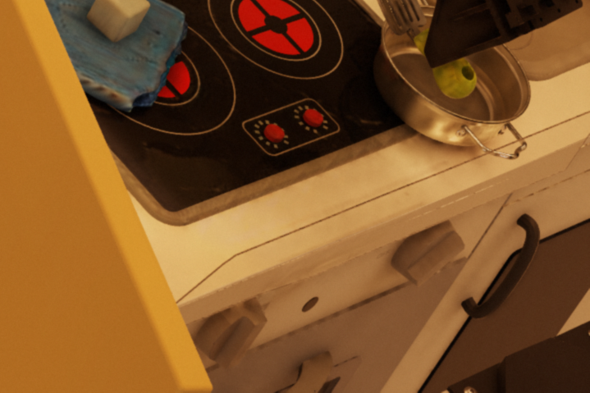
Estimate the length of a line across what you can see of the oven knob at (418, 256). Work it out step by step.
Real size ≈ 4.4 cm
Edges: (399, 273), (454, 227)
Size in pixels = √((454 − 399)² + (273 − 227)²) = 72 px
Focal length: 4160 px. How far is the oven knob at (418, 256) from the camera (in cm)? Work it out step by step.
Depth = focal length × real size ÷ size in pixels = 4160 × 4.4 ÷ 72 = 254.2 cm
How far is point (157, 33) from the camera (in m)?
2.501
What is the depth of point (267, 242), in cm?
236.5
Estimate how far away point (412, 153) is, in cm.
253.6
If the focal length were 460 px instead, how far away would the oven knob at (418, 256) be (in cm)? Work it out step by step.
Depth = focal length × real size ÷ size in pixels = 460 × 4.4 ÷ 72 = 28.1 cm
